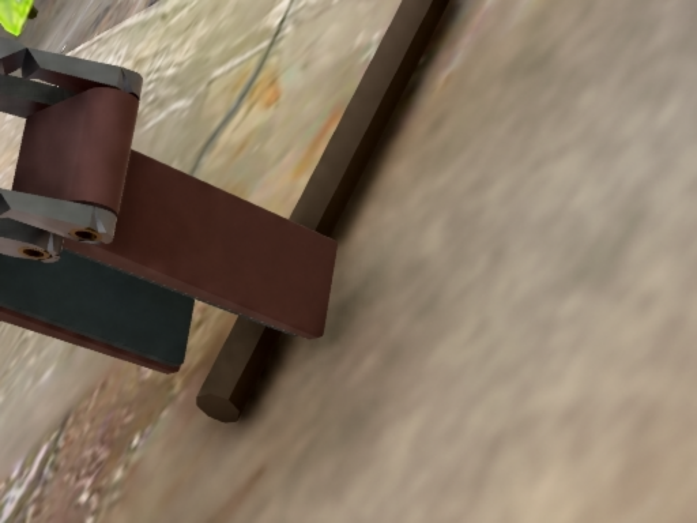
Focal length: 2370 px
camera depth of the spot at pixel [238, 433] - 48.9 cm
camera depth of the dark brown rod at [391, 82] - 53.1 cm
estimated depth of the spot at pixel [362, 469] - 43.3 cm
